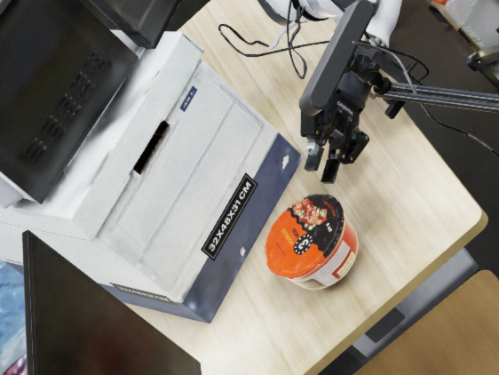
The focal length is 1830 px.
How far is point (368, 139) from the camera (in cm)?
274.5
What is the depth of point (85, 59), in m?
2.636
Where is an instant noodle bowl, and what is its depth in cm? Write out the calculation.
Position in the image: (314, 226)
Edge pixels: (268, 268), (350, 223)
Size in pixels = sqrt((350 - 268)^2 + (268 - 223)^2) = 94 px
Physical size ≈ 13.6 cm
Depth = focal length * physical size / size in pixels = 1830 * 13.6 / 94 = 264.8 cm
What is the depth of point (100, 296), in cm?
243.8
